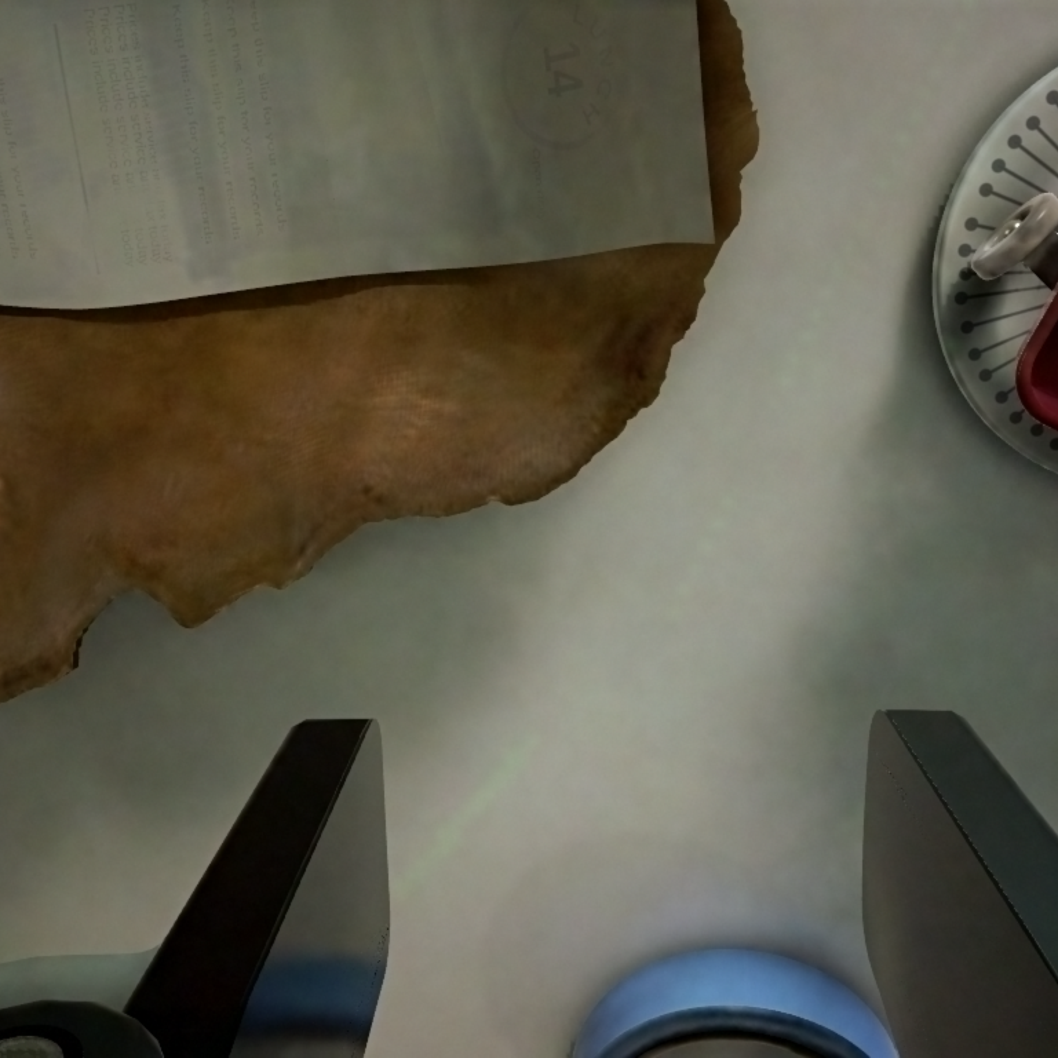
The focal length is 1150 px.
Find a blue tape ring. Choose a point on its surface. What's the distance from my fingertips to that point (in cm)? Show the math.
Where the fingertips would meet: pixel (625, 823), depth ≈ 9.4 cm
Blue tape ring: pixel (761, 1011), depth ≈ 30.2 cm
Ahead = object depth - fingertip depth = 30.2 - 9.4 = 20.8 cm
Right of the fingertips ≈ 4.3 cm
Down from the fingertips ≈ 10.3 cm
Distance = √(ahead² + right² + down²) = √(20.8² + 4.3² + 10.3²) = 23.6 cm
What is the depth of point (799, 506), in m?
0.290
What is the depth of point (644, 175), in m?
0.221
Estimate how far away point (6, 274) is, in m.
0.278
